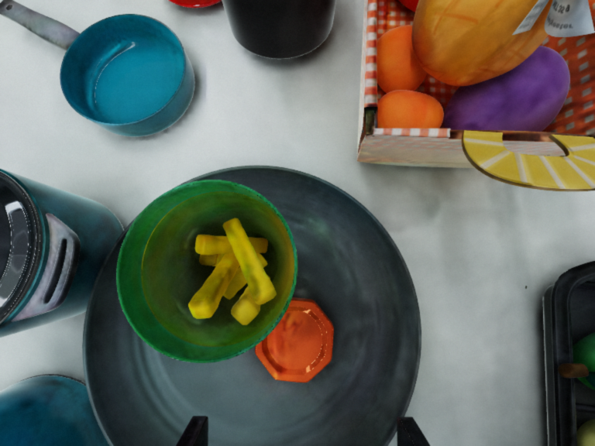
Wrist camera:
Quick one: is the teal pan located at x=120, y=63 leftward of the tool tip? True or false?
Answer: true
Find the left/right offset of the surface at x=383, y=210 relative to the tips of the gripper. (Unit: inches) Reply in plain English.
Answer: Best guess: 3.1 in right.
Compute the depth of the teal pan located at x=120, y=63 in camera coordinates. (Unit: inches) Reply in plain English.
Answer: It's roughly 9.9 in from the lens.
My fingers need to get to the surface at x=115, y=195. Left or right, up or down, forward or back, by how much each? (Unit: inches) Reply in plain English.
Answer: 7.0 in left, 5.0 in up and 4.2 in forward to get there.
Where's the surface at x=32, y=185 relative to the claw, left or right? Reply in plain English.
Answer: The answer is left.
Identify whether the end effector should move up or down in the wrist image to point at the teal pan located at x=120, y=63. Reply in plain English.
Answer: Up, toward the teal pan located at x=120, y=63.
